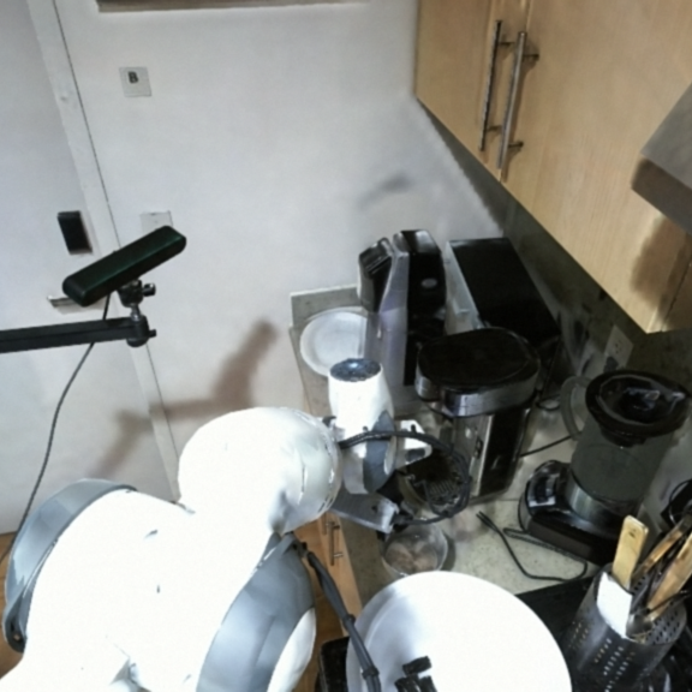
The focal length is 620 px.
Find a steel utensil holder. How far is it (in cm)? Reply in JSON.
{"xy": [591, 648], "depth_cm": 85.0}
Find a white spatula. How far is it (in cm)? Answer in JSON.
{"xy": [612, 592], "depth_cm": 78.3}
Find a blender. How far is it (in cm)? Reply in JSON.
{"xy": [609, 469], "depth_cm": 100.3}
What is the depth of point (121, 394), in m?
1.874
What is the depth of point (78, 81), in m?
1.176
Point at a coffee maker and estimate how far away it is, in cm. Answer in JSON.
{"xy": [475, 405], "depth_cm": 104.0}
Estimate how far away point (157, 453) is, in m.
2.068
